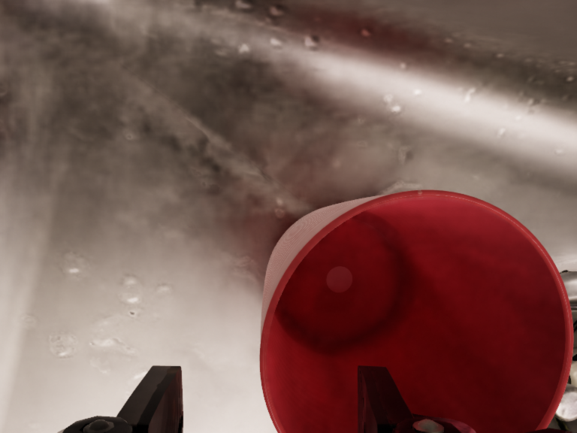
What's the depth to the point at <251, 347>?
I'd estimate 21.9cm.

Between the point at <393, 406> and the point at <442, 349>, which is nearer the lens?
Pretty sure it's the point at <393, 406>.

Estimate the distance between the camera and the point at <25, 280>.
The camera is 20.4cm from the point at <25, 280>.

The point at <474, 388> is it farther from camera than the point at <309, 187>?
no

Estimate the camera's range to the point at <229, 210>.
About 21.2cm from the camera.

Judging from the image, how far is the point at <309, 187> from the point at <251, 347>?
Looks like 6.4cm.

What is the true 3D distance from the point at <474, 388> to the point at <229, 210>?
Estimated: 10.1cm.

